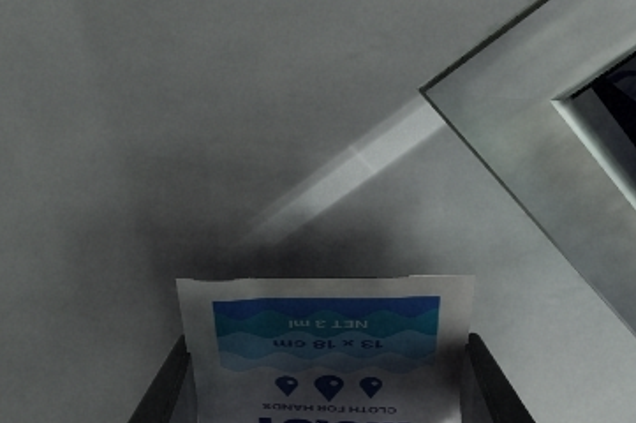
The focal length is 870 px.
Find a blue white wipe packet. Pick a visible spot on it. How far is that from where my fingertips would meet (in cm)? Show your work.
Where the fingertips would meet: pixel (330, 360), depth ≈ 16.5 cm
Blue white wipe packet: pixel (356, 393), depth ≈ 16.3 cm
Ahead = object depth - fingertip depth = 16.3 - 16.5 = -0.2 cm
Right of the fingertips ≈ 0.5 cm
Down from the fingertips ≈ 0.6 cm
Total distance = √(ahead² + right² + down²) = √((-0.2)² + 0.5² + 0.6²) = 0.8 cm
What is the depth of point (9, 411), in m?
0.198
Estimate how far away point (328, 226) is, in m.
0.168
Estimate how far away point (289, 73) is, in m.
0.149
